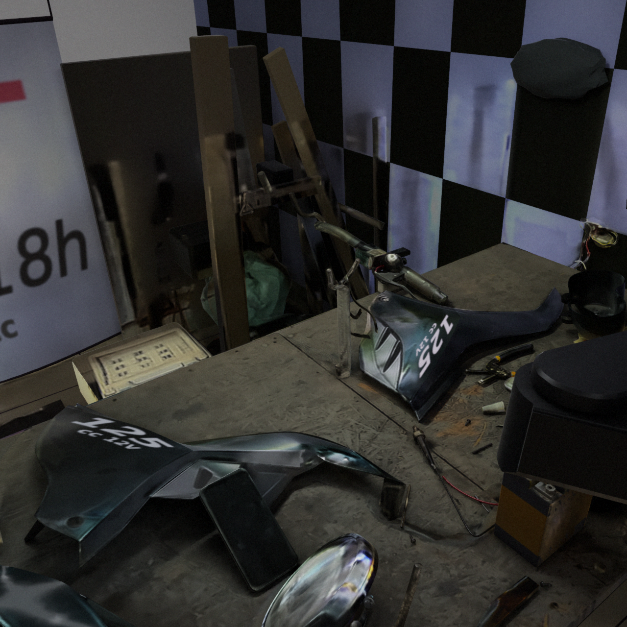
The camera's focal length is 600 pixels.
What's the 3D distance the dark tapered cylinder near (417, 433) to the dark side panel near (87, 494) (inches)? 20.3
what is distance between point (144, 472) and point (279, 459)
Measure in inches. 7.9
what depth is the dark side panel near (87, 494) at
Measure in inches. 32.8
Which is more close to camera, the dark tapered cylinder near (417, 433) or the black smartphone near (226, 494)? black smartphone
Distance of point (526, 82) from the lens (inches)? 70.7
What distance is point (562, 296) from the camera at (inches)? 52.5
